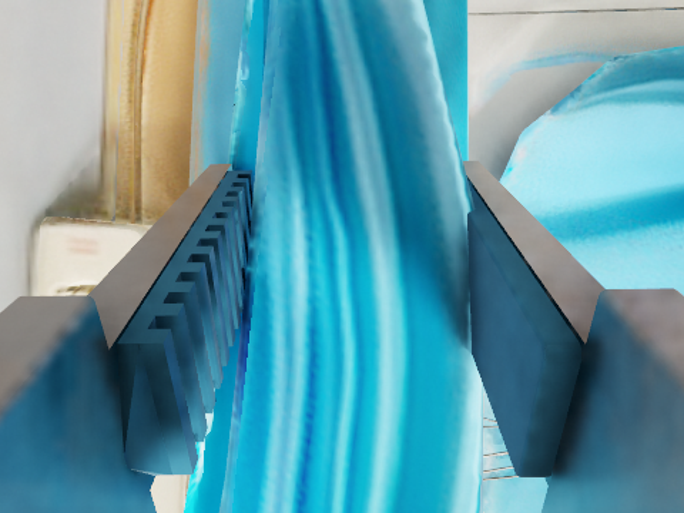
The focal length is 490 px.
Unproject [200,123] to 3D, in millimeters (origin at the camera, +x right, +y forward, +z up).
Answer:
(-49, 170, 46)

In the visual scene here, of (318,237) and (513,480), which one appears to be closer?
(318,237)

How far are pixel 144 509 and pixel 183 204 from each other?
0.123ft

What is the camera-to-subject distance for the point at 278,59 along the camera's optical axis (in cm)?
7.2

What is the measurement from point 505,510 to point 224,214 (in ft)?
0.526

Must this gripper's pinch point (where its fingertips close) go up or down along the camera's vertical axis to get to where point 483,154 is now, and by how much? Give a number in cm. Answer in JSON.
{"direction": "up", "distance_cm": 2.9}

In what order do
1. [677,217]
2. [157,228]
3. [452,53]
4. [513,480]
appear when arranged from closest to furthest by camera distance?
[157,228]
[452,53]
[677,217]
[513,480]

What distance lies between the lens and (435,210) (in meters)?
0.065

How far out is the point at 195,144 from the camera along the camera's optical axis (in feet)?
0.564

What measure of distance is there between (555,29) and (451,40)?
110 millimetres

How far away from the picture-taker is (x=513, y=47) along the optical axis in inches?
7.02

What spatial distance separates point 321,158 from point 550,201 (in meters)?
0.115

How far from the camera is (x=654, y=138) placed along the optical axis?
148mm

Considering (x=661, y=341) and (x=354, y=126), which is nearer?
(x=661, y=341)

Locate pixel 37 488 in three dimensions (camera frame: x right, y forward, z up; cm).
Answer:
(-1.9, 3.0, -1.4)

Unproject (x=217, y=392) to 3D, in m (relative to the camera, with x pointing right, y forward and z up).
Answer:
(-0.023, 0.090, -0.025)

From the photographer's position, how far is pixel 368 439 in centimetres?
6.5

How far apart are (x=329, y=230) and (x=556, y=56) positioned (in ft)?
0.491

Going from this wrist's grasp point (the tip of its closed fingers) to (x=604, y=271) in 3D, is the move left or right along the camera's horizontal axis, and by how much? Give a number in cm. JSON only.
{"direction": "right", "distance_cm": 8.2}

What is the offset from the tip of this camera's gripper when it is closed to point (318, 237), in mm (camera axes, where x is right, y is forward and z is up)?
(-4, -20, -5)

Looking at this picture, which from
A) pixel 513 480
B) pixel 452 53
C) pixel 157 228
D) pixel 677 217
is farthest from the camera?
pixel 513 480

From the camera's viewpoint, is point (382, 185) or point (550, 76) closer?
point (382, 185)

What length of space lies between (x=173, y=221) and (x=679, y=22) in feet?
0.609

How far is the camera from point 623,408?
0.034 m

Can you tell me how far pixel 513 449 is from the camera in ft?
0.157

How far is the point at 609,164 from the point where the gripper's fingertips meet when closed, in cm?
10.7

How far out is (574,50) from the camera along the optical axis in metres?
0.174
